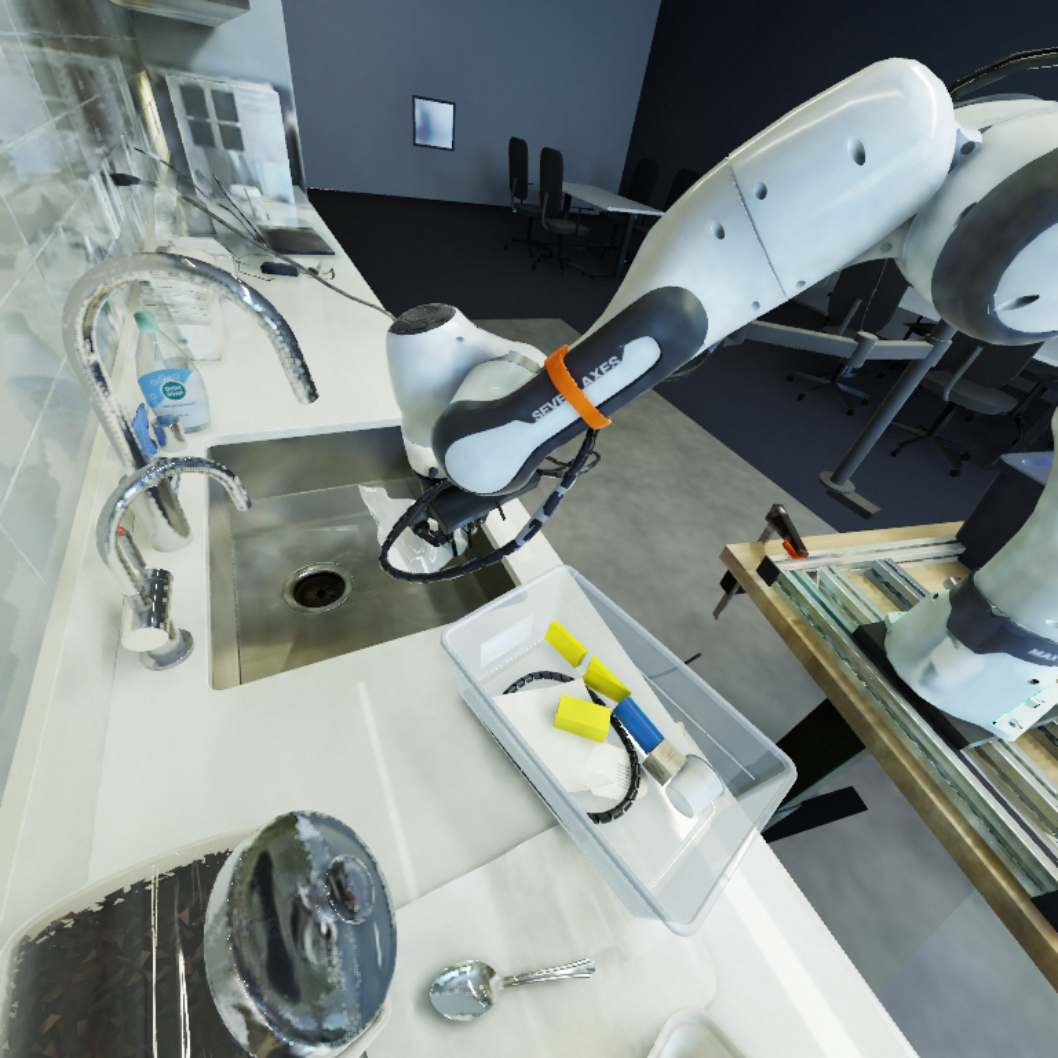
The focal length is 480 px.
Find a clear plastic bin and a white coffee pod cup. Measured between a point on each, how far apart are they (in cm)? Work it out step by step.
Clear plastic bin: pixel (668, 887), depth ≈ 45.2 cm
White coffee pod cup: pixel (696, 774), depth ≈ 50.1 cm
Difference across the image ≈ 9.3 cm
Depth difference = 50.1 − 45.2 = 4.9 cm
Total distance = √(difference across the image² + depth difference²) = √(9.3² + 4.9²) = 10.5 cm
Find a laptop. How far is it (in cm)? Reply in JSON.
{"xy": [309, 245], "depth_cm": 184.0}
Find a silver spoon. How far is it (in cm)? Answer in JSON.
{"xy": [460, 987], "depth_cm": 38.6}
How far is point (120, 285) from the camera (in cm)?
48.0
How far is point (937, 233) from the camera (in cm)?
29.7
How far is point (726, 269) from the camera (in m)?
0.327
